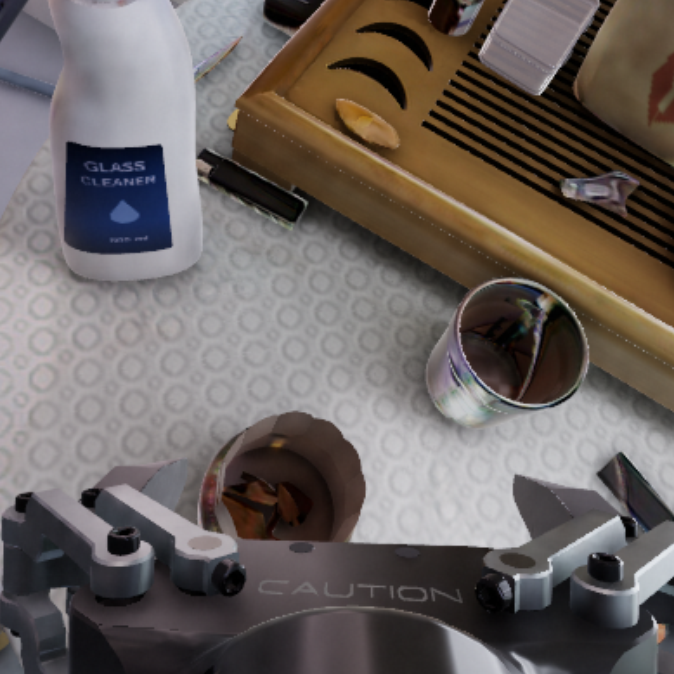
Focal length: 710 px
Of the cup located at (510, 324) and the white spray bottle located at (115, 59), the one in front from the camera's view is the white spray bottle.
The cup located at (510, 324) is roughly 0.089m across.
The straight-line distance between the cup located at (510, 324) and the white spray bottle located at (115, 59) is 0.265m.
